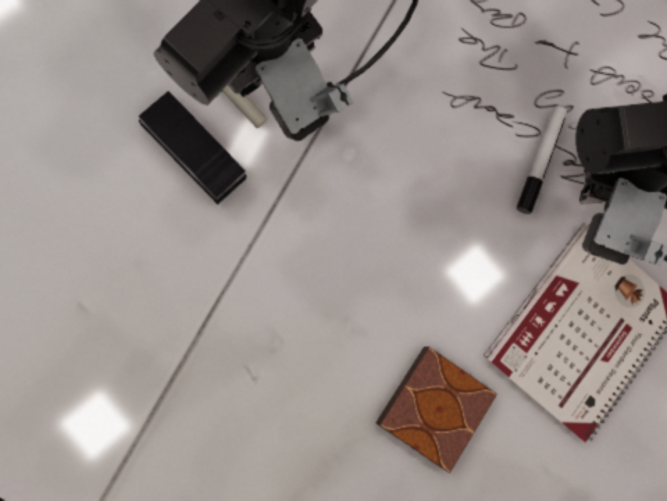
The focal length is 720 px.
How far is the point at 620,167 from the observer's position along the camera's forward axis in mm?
610

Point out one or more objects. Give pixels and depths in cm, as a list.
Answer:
- black whiteboard eraser [185,141]: 77.2 cm
- white marker [541,166]: 85.1 cm
- brown patterned box [445,418]: 79.5 cm

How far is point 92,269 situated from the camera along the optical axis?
78.0cm

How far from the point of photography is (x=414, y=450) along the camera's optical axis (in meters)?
0.808

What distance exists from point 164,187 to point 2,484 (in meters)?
0.349

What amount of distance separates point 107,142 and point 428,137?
0.367 meters

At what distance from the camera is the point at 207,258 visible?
79.9cm

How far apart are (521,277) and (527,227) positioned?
0.201 feet

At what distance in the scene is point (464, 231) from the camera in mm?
847

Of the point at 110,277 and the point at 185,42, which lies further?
the point at 110,277

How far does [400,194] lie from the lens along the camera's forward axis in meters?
0.841

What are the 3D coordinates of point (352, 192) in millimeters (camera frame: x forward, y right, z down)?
(832, 22, -67)

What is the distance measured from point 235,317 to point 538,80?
0.469 m

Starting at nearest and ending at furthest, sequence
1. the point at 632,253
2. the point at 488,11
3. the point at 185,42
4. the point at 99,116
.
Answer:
the point at 185,42, the point at 632,253, the point at 99,116, the point at 488,11

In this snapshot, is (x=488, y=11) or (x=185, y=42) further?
(x=488, y=11)

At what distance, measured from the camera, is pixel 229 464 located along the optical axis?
777 millimetres

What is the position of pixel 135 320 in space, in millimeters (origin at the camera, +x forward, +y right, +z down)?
(780, -213, 76)

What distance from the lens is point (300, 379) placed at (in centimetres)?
79.9
